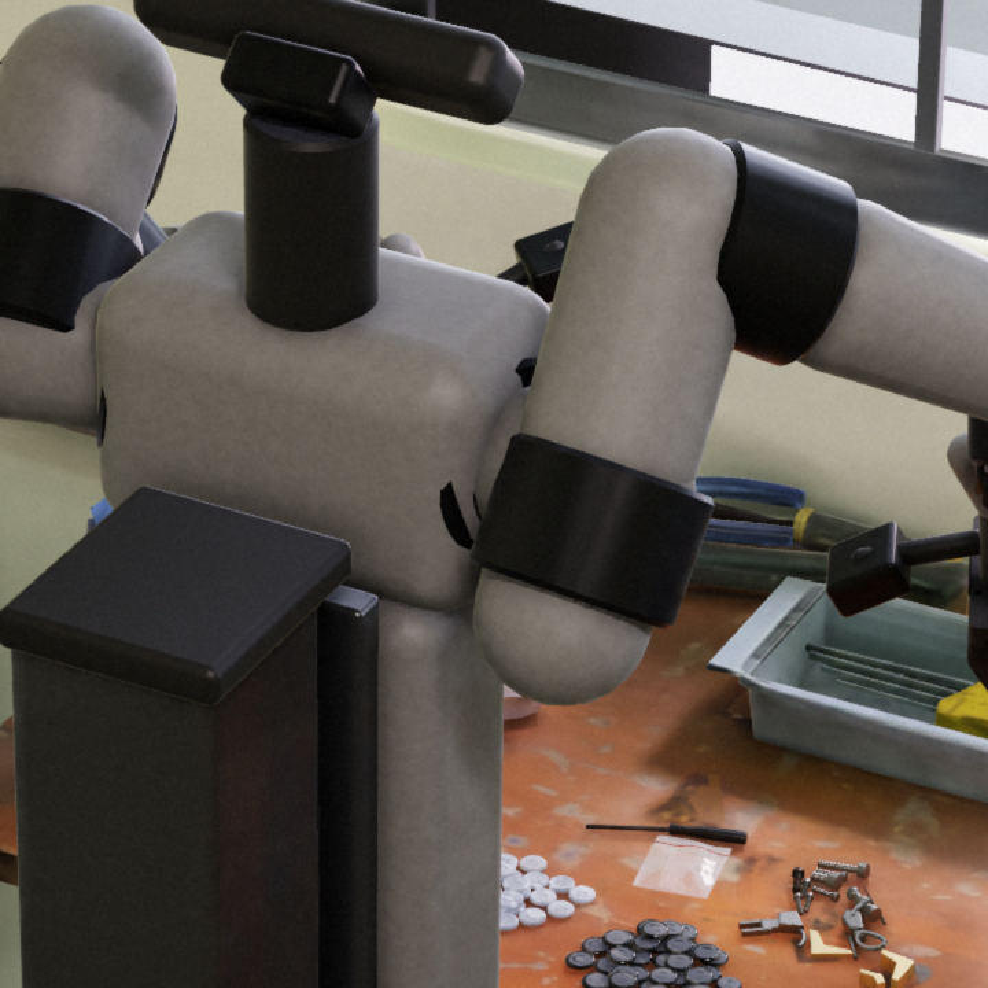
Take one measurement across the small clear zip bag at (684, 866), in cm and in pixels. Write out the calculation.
Actual size ≈ 4.2 cm
Opposite edges: (645, 859), (720, 873)
Apparent size = √((720 - 645)² + (873 - 859)²) = 76 px
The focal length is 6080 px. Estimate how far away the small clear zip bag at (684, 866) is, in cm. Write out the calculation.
Distance from the camera = focal length · actual size / apparent size = 6080 · 4.2 / 76 = 336.0 cm
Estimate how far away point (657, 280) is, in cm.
265.4
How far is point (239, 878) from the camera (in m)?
2.680
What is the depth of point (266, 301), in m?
2.697
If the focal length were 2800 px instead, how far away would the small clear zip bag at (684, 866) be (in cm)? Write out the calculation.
Distance from the camera = focal length · actual size / apparent size = 2800 · 4.2 / 76 = 154.7 cm
